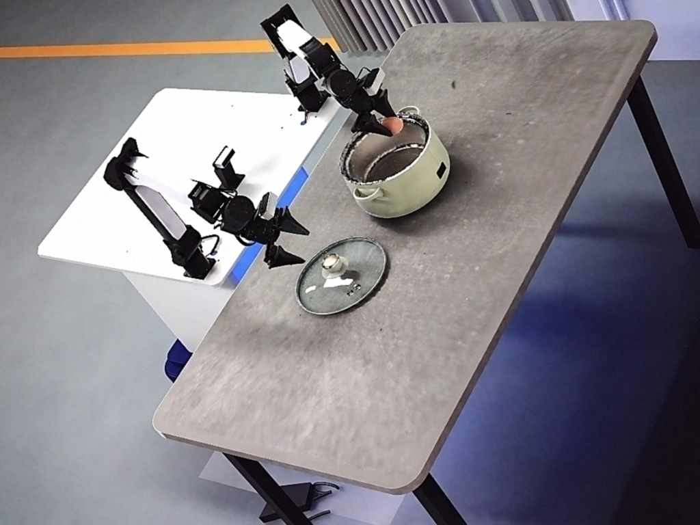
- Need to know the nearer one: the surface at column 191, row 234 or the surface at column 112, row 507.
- The surface at column 191, row 234.
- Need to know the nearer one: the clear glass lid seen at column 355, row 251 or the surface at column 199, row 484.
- The clear glass lid seen at column 355, row 251.
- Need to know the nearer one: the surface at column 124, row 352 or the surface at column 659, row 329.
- The surface at column 659, row 329.
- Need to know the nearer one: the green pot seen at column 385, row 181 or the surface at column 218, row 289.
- The green pot seen at column 385, row 181.
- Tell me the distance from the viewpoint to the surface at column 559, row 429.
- 3.44 m.
